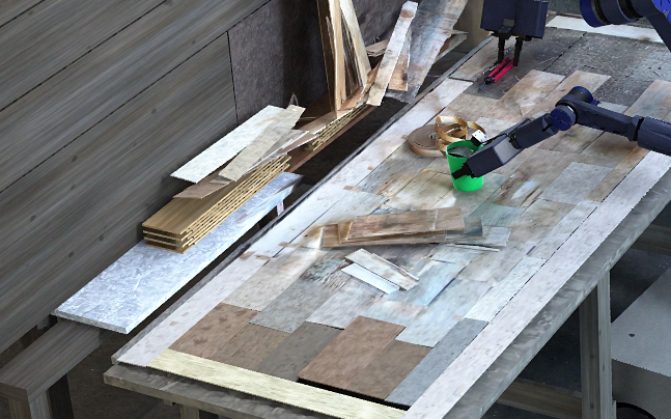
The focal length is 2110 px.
| the long light wooden board at (145, 350) z-depth | 4.02 m |
| the wooden tile at (476, 230) z-depth | 4.29 m |
| camera range to the spot at pixel (258, 363) | 3.94 m |
| the spot at pixel (113, 408) z distance from camera | 5.18 m |
| viewer distance to the spot at pixel (612, 9) | 4.01 m |
| more remote of the spot at pixel (662, 414) and the spot at pixel (250, 362) | the spot at pixel (662, 414) |
| Euclidean the spot at pixel (211, 228)–the wooden tile at (476, 230) | 0.54 m |
